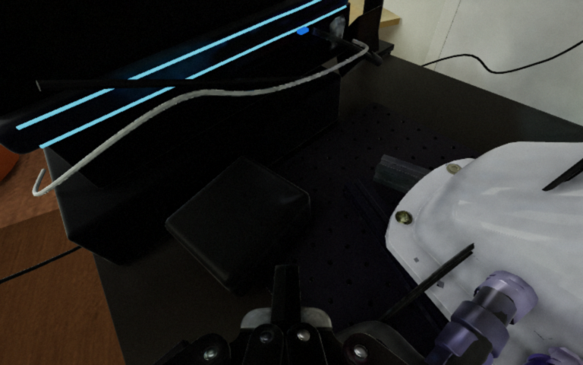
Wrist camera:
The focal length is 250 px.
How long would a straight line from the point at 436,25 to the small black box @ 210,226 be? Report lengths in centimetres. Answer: 100.1
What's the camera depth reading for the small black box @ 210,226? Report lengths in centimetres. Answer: 23.5
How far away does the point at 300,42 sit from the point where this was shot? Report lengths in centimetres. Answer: 31.1
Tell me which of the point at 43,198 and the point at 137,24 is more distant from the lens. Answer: point at 43,198
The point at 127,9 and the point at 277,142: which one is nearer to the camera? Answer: point at 127,9
